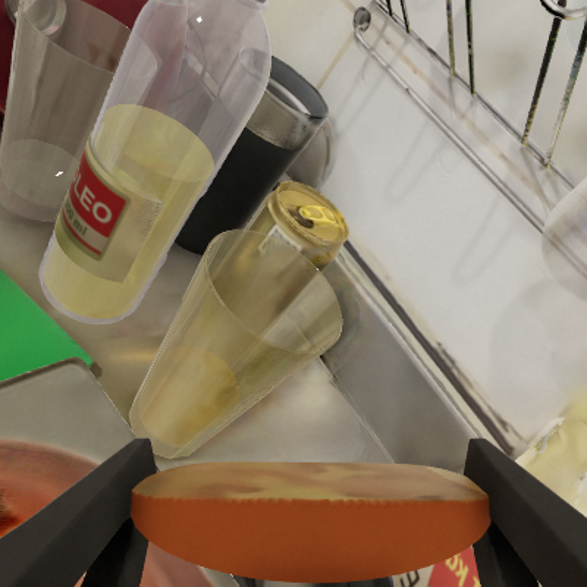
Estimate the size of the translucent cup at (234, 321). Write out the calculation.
Real size ≈ 13.7 cm
Endpoints: (135, 397), (311, 262)
Size in the image = √((311 − 135)² + (397 − 262)²) = 222 px
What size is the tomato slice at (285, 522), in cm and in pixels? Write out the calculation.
Real size ≈ 6.1 cm
Endpoints: (133, 522), (490, 522)
Size in the image = 490 − 133 = 357 px
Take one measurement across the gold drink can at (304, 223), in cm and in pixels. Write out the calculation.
Real size ≈ 5.5 cm
Endpoints: (264, 200), (342, 245)
Size in the image = √((342 − 264)² + (245 − 200)²) = 90 px
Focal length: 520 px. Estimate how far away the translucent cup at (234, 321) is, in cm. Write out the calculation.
Depth = focal length × real size / size in the image = 520 × 13.7 / 222 = 32.1 cm
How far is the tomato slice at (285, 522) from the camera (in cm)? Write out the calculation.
Depth = focal length × real size / size in the image = 520 × 6.1 / 357 = 8.9 cm
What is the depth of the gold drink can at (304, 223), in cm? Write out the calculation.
Depth = focal length × real size / size in the image = 520 × 5.5 / 90 = 31.8 cm
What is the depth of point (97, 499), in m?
0.079
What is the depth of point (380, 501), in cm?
8.8
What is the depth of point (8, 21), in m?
0.416
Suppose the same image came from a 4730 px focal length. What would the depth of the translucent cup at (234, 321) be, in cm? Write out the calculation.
Depth = focal length × real size / size in the image = 4730 × 13.7 / 222 = 291.9 cm
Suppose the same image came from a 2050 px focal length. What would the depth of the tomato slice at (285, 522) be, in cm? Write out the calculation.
Depth = focal length × real size / size in the image = 2050 × 6.1 / 357 = 35.0 cm
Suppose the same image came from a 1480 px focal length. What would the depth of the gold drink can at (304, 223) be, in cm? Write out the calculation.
Depth = focal length × real size / size in the image = 1480 × 5.5 / 90 = 90.4 cm
